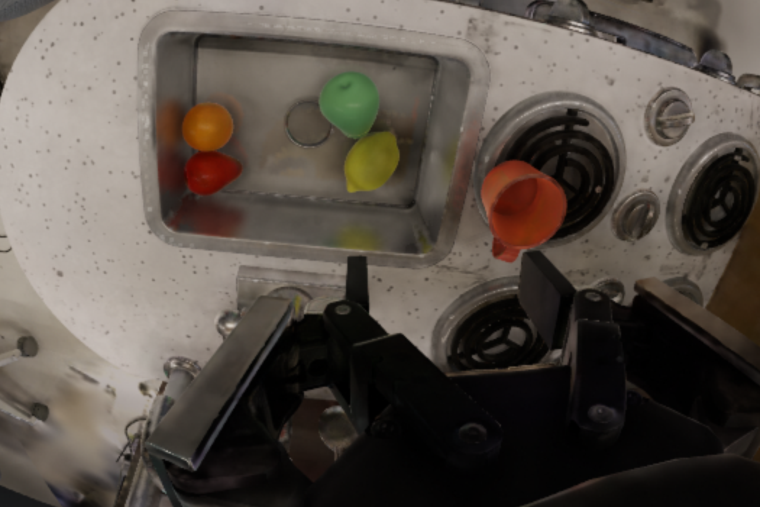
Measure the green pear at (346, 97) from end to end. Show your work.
Real span ≈ 4.8 cm
Edge pixels: (327, 81), (374, 120)
Span in the image = √((374 - 327)² + (120 - 81)²) = 61 px
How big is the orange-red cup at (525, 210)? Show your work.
Real span ≈ 6.2 cm
Edge pixels: (516, 160), (533, 247)
Span in the image = √((533 - 516)² + (247 - 160)²) = 89 px
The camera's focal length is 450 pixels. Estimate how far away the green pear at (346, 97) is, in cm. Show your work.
Depth = focal length · real span / span in the image = 450 · 4.8 / 61 = 35.4 cm
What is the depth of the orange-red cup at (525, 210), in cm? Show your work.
Depth = focal length · real span / span in the image = 450 · 6.2 / 89 = 31.3 cm
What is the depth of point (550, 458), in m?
0.067
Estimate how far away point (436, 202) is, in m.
0.367
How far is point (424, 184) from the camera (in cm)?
39.6
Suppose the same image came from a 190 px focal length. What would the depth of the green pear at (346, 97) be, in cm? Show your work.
Depth = focal length · real span / span in the image = 190 · 4.8 / 61 = 15.0 cm
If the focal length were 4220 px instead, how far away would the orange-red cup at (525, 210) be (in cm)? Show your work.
Depth = focal length · real span / span in the image = 4220 · 6.2 / 89 = 294.0 cm
